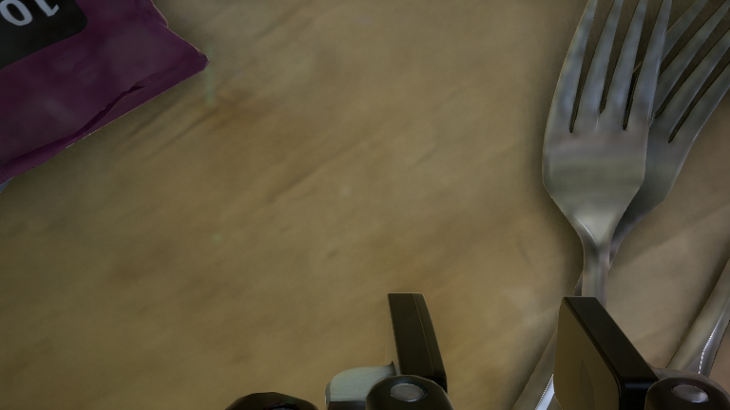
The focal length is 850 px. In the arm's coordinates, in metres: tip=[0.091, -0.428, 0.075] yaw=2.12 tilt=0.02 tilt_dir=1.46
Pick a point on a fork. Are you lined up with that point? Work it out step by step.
Fork: pixel (597, 200)
Going straight down, the gripper lands at: (442, 230)
Offset right in the picture ≈ 0.038 m
Offset up in the picture ≈ 0.012 m
Picture right, in the arm's axes = (cos(yaw), sin(yaw)) = (cos(2.12), sin(2.12)) = (-0.522, 0.853)
Picture up, in the arm's axes = (-sin(yaw), cos(yaw)) = (-0.853, -0.522)
Move = offset right * picture right + offset up * picture up = 0.038 * (-0.522, 0.853) + 0.012 * (-0.853, -0.522) = (-0.030, 0.026) m
Goal = tip + move = (0.091, -0.428) + (-0.030, 0.026) = (0.061, -0.402) m
Length of the move = sqrt((-0.030)^2 + 0.026^2) = 0.040 m
Lined up (within 0.02 m)? 0.040 >= 0.02, so no
